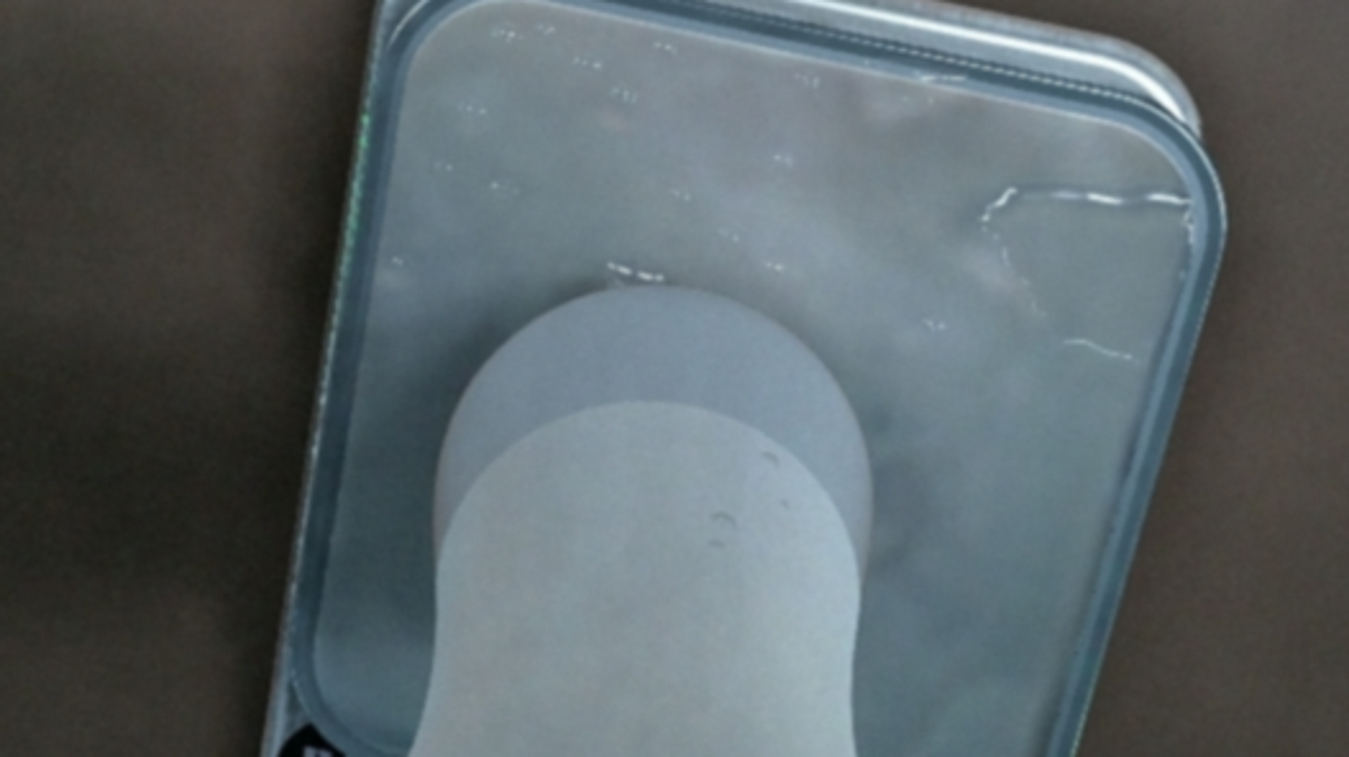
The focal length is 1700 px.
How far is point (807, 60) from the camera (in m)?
0.272
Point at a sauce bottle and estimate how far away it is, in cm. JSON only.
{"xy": [710, 563], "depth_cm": 19.2}
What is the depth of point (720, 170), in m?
0.277
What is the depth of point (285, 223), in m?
0.321
